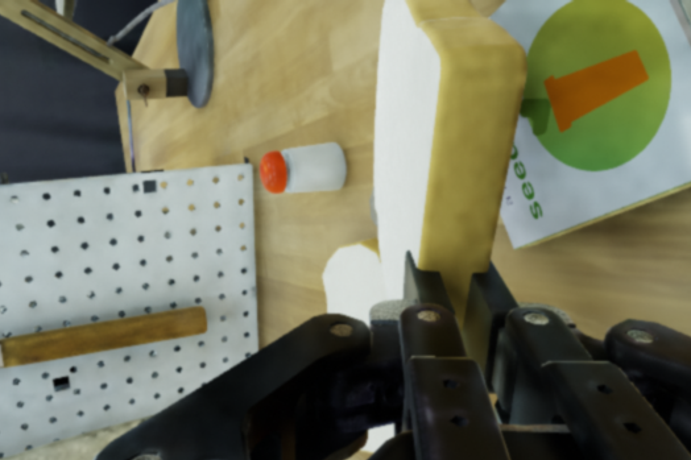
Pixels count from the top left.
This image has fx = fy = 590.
the small white bottle at (303, 177) grip opening (centimetres): 4.3
closest between the hammer at (170, 326) and the small white bottle at (303, 177): small white bottle
the desk lamp at (174, 81) distance from viewpoint (centimetres): 73.5
